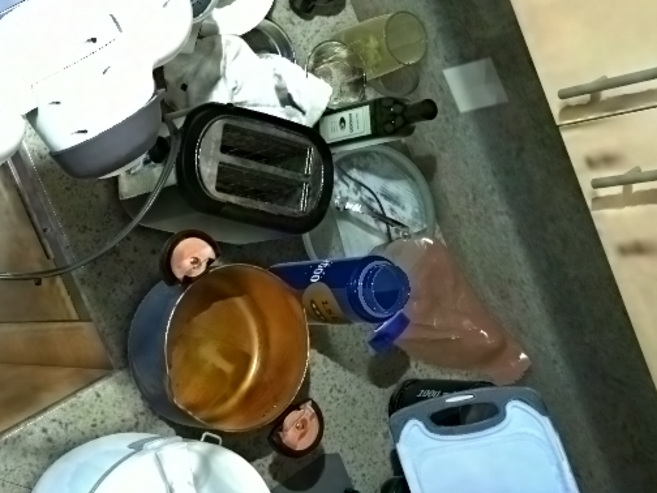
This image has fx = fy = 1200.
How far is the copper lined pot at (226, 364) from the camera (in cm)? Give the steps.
Actual span ~ 24.8 cm
Edge pixels: (139, 306), (304, 375)
Span in the image = sqrt((304 - 139)**2 + (375 - 306)**2) = 179 px
Depth = focal length * actual span / span in the image = 1200 * 24.8 / 179 = 166.3 cm
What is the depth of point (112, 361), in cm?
165.7
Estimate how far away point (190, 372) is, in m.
1.698
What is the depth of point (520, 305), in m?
1.909
